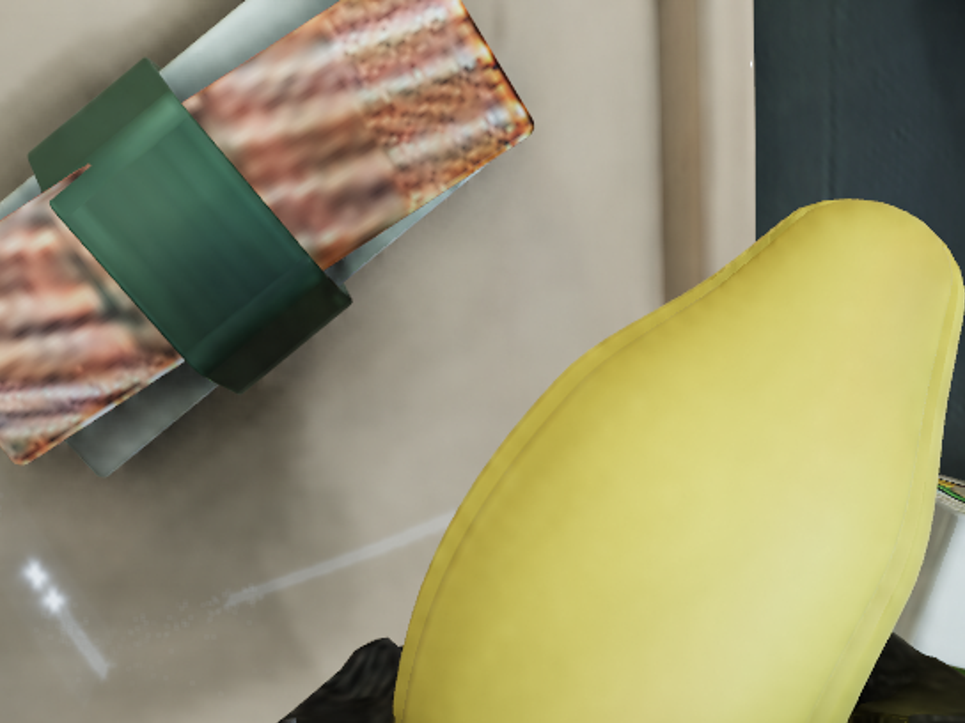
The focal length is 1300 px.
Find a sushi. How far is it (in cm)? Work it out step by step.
Position in the image: (210, 268)
Edge pixels: (113, 82), (319, 331)
Apparent size = √((319 - 113)² + (331 - 82)²) = 323 px
Physical size ≈ 3.9 cm
Distance = focal length · physical size / apparent size = 1300 · 3.9 / 323 = 15.7 cm
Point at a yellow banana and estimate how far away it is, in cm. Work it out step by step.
Position in the image: (797, 424)
Edge pixels: (487, 460), (931, 527)
Apparent size = √((931 - 487)² + (527 - 460)²) = 449 px
Physical size ≈ 3.3 cm
Distance = focal length · physical size / apparent size = 1300 · 3.3 / 449 = 9.6 cm
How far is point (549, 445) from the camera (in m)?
0.097
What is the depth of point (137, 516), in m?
0.193
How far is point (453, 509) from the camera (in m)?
0.200
